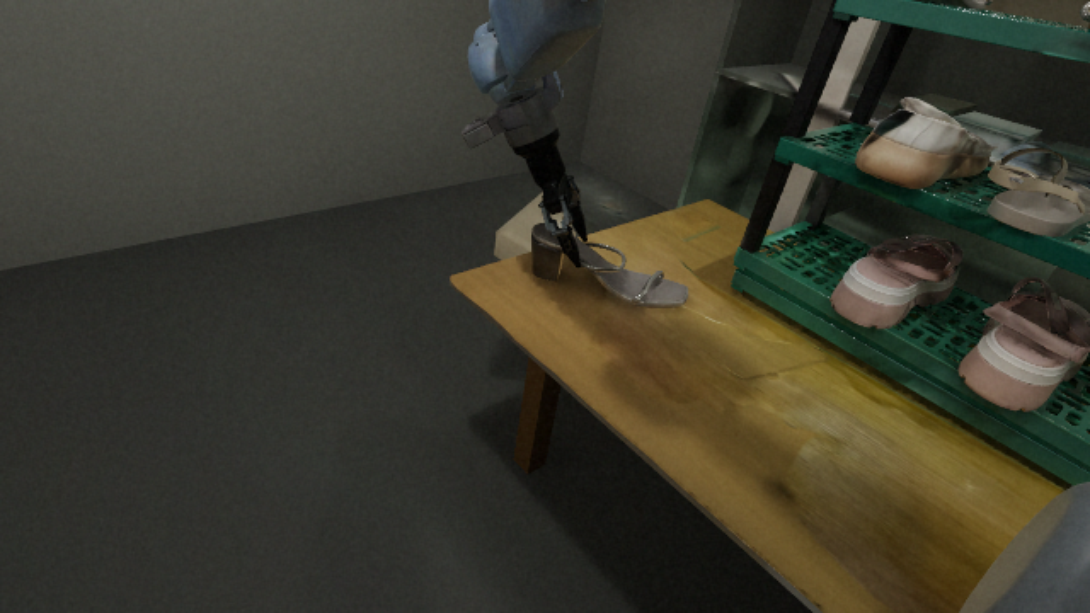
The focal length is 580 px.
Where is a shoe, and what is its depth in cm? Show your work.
Position in the image: (915, 155)
Edges: (906, 187), (947, 114)
Apparent span = sqrt((947 - 906)^2 + (187 - 114)^2) = 84 px
Actual span: about 10.1 cm
Distance from the camera = focal length * actual span / apparent span = 580 * 10.1 / 84 = 69.7 cm
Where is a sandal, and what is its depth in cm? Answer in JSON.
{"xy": [1043, 198], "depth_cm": 69.1}
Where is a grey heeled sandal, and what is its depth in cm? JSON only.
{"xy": [653, 288], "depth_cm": 91.1}
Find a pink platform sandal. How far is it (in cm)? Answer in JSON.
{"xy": [1038, 346], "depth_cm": 68.7}
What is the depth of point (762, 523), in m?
0.587
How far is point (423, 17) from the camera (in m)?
1.710
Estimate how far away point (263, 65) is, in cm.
150.2
